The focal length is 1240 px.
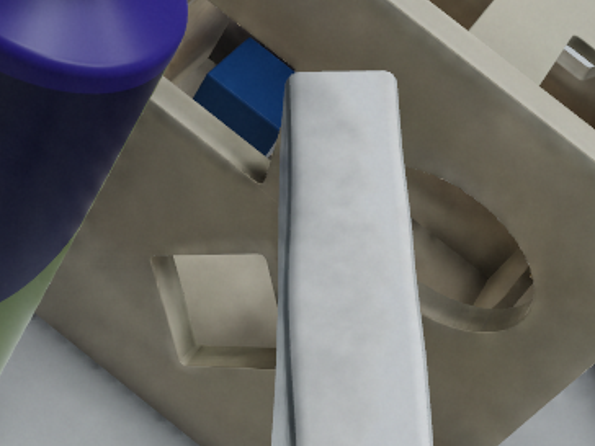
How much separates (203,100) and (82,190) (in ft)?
0.57

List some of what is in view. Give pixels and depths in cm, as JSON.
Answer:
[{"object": "white slab", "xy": [339, 255], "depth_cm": 11.3}]

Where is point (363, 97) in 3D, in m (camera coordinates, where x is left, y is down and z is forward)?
(-0.007, -0.013, 0.128)

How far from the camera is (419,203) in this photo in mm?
420

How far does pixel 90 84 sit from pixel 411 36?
70 mm

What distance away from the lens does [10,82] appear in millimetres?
195

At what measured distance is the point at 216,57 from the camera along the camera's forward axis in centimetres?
42.5

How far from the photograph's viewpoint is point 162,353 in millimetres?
318

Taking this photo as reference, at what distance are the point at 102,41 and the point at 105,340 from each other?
0.465 feet

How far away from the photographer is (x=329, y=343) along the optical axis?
0.350 ft

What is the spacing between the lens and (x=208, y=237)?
0.29 metres

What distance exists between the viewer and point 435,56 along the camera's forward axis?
9.44 inches

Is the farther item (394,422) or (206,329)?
(206,329)

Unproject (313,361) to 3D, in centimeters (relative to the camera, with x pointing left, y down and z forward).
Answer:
(-0.1, 1.2, 10.6)

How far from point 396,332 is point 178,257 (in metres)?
0.26

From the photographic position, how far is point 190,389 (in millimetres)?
320
